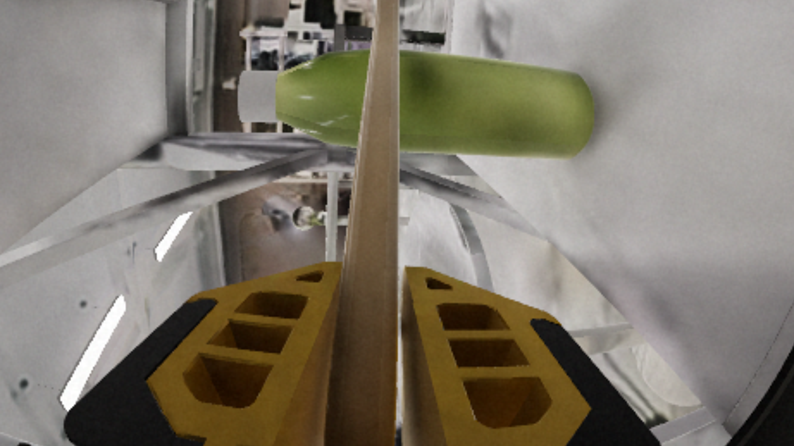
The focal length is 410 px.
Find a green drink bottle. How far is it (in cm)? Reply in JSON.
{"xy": [476, 112], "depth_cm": 22.7}
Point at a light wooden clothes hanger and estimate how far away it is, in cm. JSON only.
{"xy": [369, 376], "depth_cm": 6.6}
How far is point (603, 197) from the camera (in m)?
0.232
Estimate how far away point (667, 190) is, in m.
0.176
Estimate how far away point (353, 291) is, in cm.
7.9
